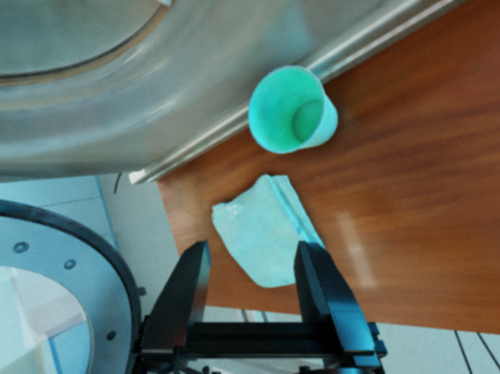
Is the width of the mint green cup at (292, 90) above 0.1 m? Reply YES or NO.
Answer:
NO
